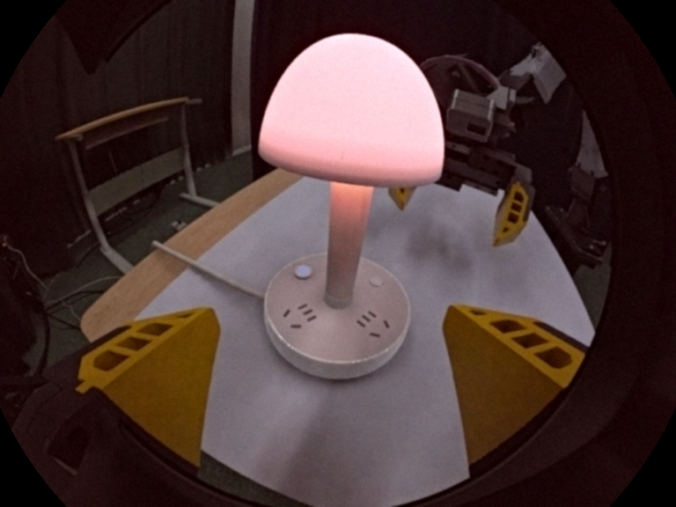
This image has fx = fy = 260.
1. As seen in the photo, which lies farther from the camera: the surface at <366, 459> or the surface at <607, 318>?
The surface at <366, 459>.
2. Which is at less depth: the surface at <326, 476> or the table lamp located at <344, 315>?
The surface at <326, 476>.
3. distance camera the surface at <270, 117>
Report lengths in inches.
3.6 inches.
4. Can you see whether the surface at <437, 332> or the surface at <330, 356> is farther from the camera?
The surface at <437, 332>.
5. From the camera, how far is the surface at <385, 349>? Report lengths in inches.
6.3 inches.
